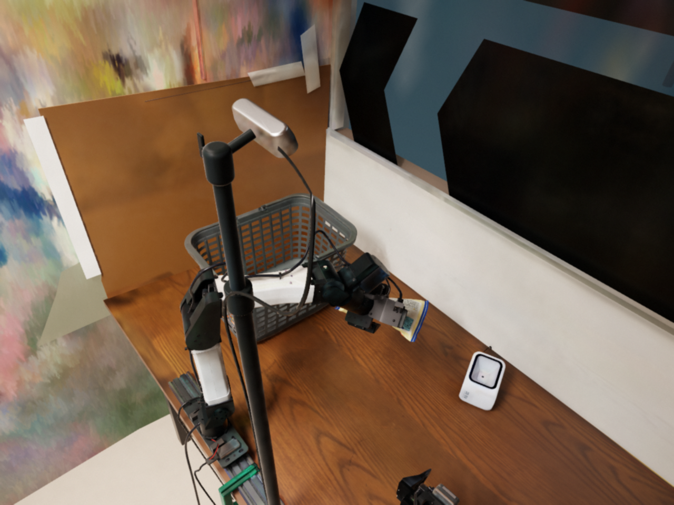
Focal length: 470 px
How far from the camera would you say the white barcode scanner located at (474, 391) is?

Maybe 1.23 metres.

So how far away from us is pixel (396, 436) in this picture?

Looks like 1.18 metres.

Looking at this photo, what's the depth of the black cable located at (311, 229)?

It's roughly 0.39 metres from the lens.

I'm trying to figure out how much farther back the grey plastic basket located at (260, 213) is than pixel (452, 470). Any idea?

By about 0.32 metres.

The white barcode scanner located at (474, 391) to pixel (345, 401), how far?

My estimate is 0.34 metres.

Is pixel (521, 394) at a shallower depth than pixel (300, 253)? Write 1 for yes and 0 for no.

1

